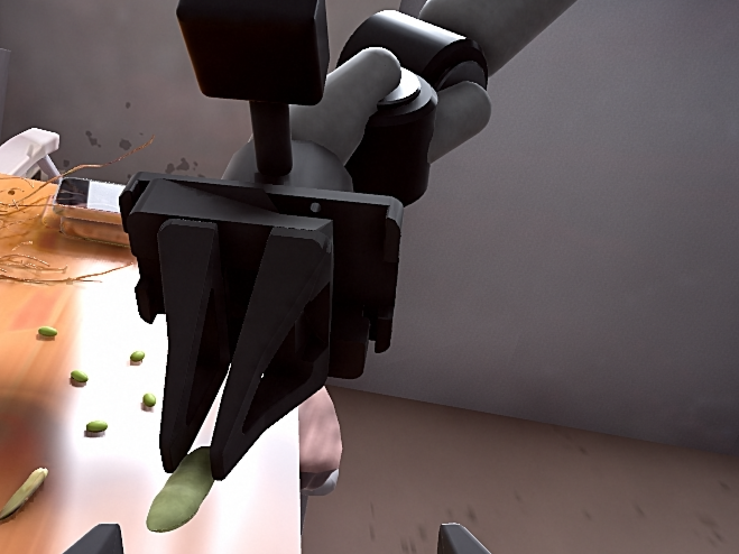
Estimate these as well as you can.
point (705, 217) distance from viewpoint: 6 ft
point (314, 138) distance from viewpoint: 1 ft
point (647, 88) distance from viewpoint: 6 ft
point (581, 532) distance from viewpoint: 6 ft
point (638, 256) distance from viewpoint: 6 ft
point (501, 252) distance from viewpoint: 6 ft
